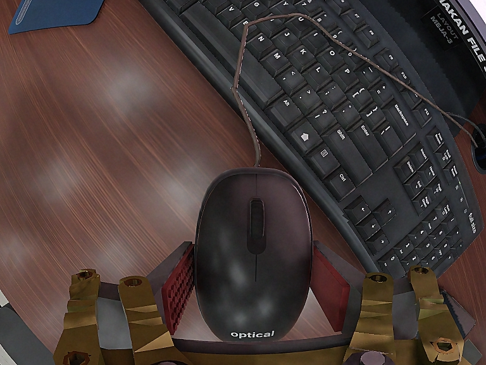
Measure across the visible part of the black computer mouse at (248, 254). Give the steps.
Real span ≈ 5.6 cm
Opposite edges: (194, 254), (312, 254)
Span in pixels = 312 - 194 = 118 px
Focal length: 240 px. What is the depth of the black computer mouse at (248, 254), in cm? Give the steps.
Depth = focal length * real span / span in pixels = 240 * 5.6 / 118 = 11.4 cm
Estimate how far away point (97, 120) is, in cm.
19.6
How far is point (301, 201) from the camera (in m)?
0.115
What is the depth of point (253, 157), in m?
0.200
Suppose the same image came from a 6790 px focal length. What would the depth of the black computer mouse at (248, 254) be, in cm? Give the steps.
Depth = focal length * real span / span in pixels = 6790 * 5.6 / 118 = 322.2 cm
